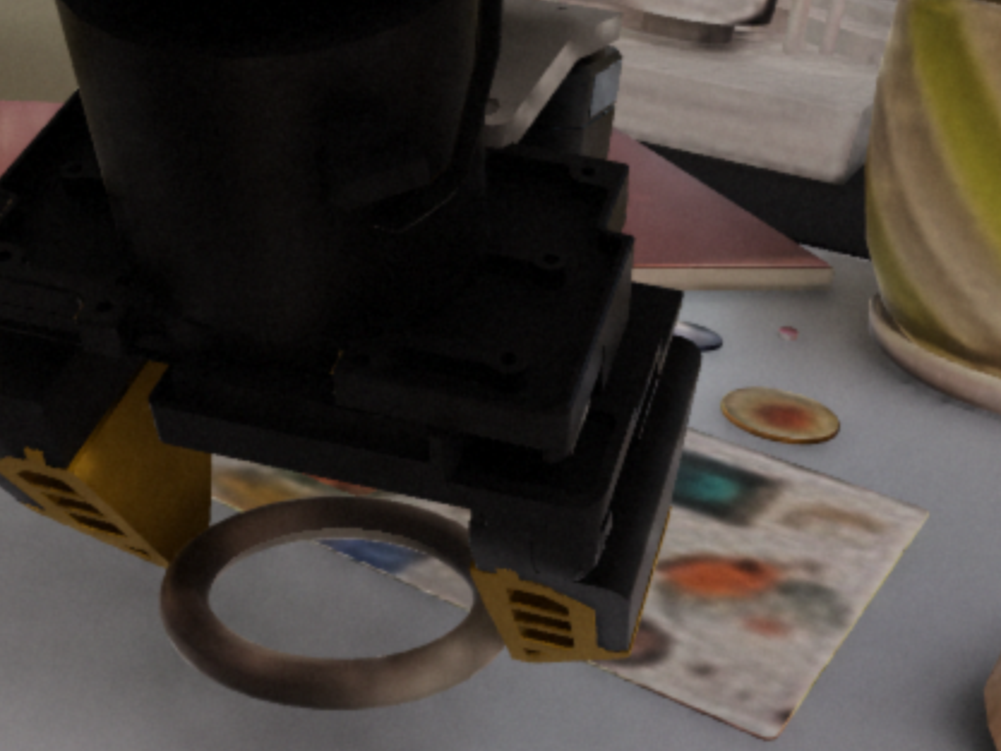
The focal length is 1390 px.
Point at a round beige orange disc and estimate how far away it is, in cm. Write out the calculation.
Position in the image: (776, 425)
Opposite edges: (720, 401), (839, 430)
Apparent size = sqrt((839 - 720)**2 + (430 - 401)**2) = 122 px
Real size ~ 4.6 cm
Depth = focal length * real size / apparent size = 1390 * 4.6 / 122 = 52.4 cm
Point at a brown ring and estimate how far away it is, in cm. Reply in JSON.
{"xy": [308, 517], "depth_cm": 30.4}
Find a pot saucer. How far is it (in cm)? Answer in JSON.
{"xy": [961, 385], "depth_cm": 55.6}
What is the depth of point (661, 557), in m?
0.419
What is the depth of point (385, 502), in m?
0.310
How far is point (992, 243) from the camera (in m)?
0.515
